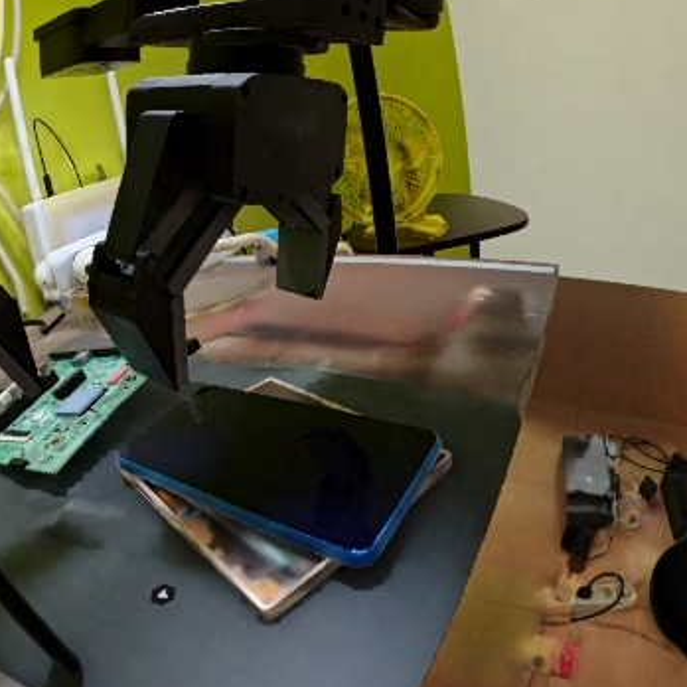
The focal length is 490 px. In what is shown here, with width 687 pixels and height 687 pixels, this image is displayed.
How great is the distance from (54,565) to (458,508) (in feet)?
0.583

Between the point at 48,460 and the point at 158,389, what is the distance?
10.4cm

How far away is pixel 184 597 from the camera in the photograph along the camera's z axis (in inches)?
6.28

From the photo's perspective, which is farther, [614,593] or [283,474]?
[614,593]

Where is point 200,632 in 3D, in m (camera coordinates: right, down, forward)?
(-0.048, 0.101, 0.145)

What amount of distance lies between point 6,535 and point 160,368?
0.442ft

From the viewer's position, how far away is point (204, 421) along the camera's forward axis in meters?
0.243

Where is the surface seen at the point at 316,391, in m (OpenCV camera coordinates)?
(-0.016, 0.029, 0.293)

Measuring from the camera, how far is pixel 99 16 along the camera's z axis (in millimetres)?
165

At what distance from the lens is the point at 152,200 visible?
14.3cm

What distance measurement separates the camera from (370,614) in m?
0.149

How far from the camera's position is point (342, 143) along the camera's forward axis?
205 millimetres

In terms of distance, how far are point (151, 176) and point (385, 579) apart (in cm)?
15.9

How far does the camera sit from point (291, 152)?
0.172m

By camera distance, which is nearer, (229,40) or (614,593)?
(229,40)

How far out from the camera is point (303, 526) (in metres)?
0.170

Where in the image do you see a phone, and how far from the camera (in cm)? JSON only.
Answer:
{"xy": [277, 460], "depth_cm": 20.8}

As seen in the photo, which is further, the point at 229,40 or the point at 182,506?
the point at 182,506
